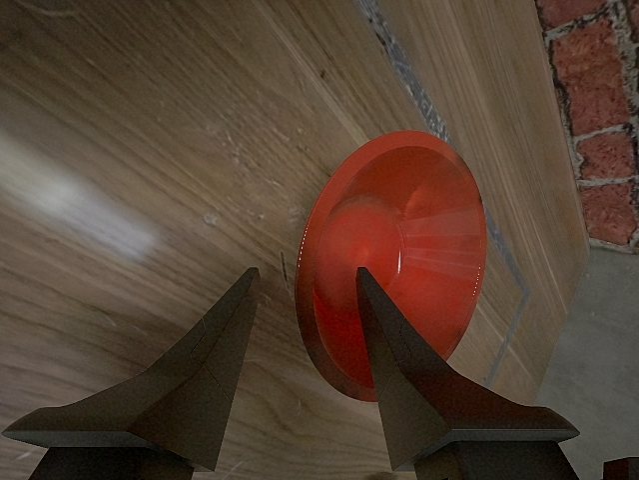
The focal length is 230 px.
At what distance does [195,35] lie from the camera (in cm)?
12.6

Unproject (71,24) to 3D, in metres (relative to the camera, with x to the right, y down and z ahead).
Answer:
(-0.110, -0.095, 0.103)

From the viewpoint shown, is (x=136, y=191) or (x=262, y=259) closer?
(x=136, y=191)

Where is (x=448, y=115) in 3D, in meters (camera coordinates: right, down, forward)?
(0.132, -0.127, 0.237)

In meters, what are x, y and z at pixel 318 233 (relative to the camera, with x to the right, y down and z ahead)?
(-0.001, -0.003, 0.106)

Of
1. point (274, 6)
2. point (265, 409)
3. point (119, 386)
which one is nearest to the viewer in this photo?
point (119, 386)

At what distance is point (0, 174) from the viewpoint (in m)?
0.097

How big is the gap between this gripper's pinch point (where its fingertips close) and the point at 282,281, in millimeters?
52

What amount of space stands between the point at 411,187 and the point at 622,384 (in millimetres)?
599

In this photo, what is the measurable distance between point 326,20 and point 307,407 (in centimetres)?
28.9

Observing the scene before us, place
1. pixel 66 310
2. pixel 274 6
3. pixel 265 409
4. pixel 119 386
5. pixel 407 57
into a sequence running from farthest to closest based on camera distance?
pixel 407 57 > pixel 265 409 > pixel 274 6 > pixel 66 310 > pixel 119 386

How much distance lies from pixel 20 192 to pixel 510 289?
0.495m

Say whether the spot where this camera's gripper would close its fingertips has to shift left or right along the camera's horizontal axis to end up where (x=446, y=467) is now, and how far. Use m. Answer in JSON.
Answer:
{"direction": "right", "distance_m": 0.036}

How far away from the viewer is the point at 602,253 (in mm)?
534

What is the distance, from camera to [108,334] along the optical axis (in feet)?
0.395

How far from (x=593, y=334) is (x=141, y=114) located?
77.5 centimetres

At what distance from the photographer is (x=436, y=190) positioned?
0.172 m

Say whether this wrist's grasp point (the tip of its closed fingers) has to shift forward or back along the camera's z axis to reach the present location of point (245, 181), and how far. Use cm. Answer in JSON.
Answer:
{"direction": "forward", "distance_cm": 2.7}

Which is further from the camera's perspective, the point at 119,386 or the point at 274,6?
the point at 274,6

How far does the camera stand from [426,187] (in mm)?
172

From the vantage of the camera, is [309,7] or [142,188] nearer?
[142,188]

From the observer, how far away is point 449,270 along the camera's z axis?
0.628 feet

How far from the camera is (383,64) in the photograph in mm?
190

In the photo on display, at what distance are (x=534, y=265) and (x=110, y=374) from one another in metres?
0.537

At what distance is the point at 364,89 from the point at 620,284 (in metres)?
0.699

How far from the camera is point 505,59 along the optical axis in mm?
278

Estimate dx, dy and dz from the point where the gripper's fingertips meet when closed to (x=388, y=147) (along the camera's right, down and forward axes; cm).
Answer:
(4.2, -6.6, 0.2)
